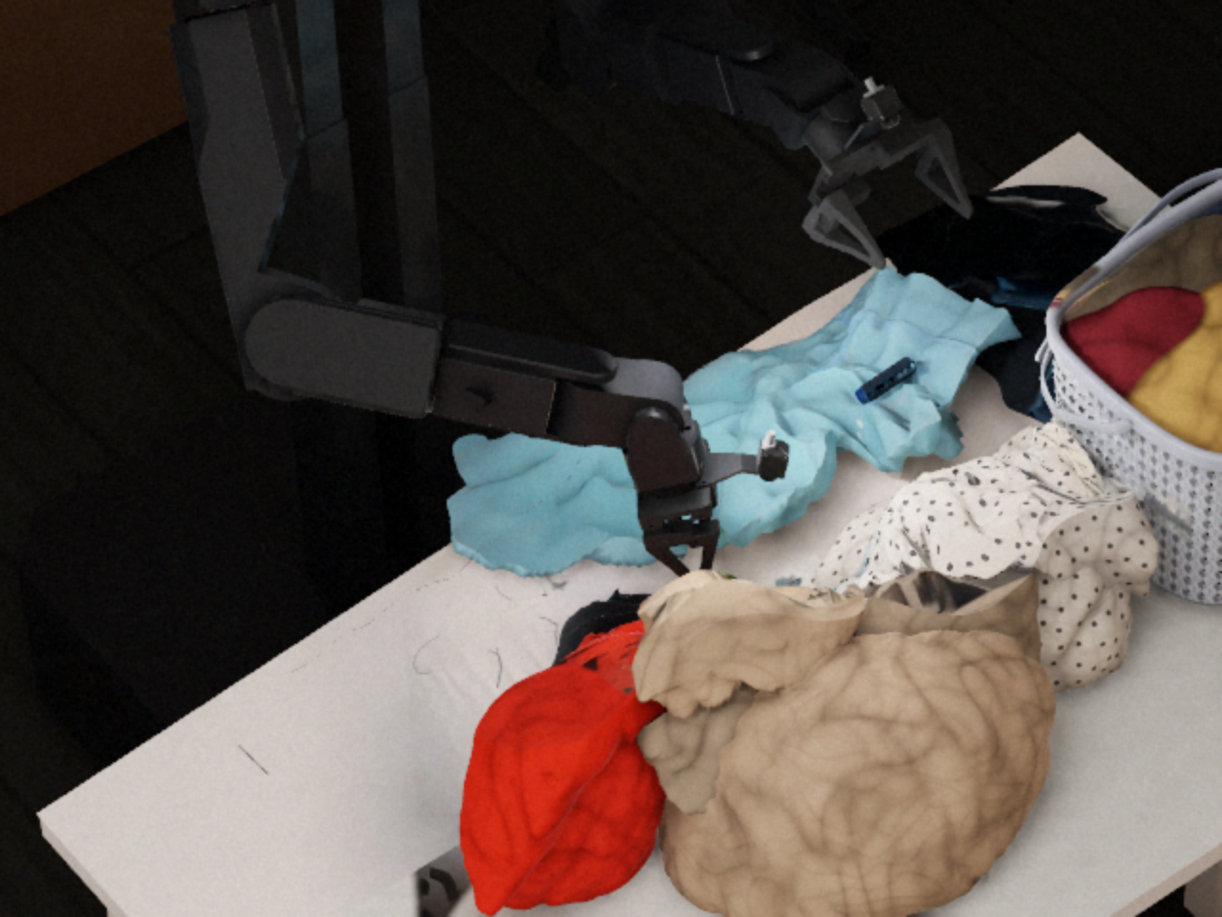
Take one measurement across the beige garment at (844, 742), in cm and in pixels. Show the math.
Physical span ≈ 35.3 cm
Edges: (637, 744), (1047, 741)
Span in pixels = √((1047 - 637)² + (744 - 741)²) = 410 px
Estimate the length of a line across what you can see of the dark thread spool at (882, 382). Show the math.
Physical span ≈ 6.3 cm
Edges: (858, 399), (914, 361)
Span in pixels = √((914 - 858)² + (399 - 361)²) = 68 px
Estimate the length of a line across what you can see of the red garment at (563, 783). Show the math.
Physical span ≈ 21.3 cm
Edges: (563, 659), (563, 905)
Span in pixels = 905 - 659 = 246 px
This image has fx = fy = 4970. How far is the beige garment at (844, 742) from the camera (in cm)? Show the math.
Distance = focal length × physical span / span in pixels = 4970 × 35.3 / 410 = 427.9 cm
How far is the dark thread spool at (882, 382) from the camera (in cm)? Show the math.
Distance = focal length × physical span / span in pixels = 4970 × 6.3 / 68 = 460.5 cm
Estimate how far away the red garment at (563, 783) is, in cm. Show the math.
Distance = focal length × physical span / span in pixels = 4970 × 21.3 / 246 = 430.3 cm
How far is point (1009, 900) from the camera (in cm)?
425.1
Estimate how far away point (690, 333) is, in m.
5.773
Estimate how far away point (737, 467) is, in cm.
435.6
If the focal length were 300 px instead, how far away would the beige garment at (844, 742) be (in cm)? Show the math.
Distance = focal length × physical span / span in pixels = 300 × 35.3 / 410 = 25.8 cm
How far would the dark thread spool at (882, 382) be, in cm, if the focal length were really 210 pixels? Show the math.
Distance = focal length × physical span / span in pixels = 210 × 6.3 / 68 = 19.5 cm
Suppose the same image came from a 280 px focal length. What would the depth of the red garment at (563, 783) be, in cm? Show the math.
Distance = focal length × physical span / span in pixels = 280 × 21.3 / 246 = 24.2 cm
